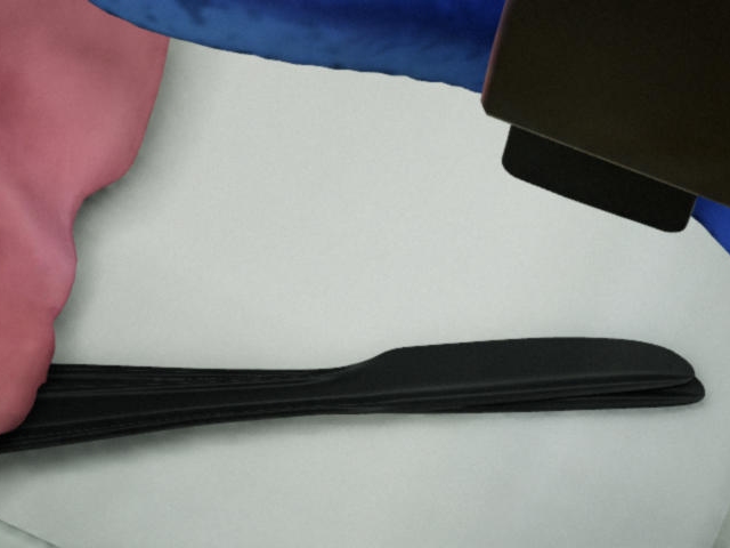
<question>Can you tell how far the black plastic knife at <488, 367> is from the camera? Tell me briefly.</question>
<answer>That's 48.9 cm.</answer>
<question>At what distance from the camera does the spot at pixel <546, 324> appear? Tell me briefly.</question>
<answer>49.8 cm, roughly.</answer>
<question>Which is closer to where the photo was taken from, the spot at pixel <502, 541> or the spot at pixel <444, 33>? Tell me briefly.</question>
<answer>The spot at pixel <444, 33> is closer to the camera.</answer>
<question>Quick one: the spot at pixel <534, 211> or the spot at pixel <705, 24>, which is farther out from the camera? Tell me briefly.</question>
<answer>The spot at pixel <534, 211>.</answer>
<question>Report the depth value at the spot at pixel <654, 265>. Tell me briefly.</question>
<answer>Maybe 50.6 cm.</answer>
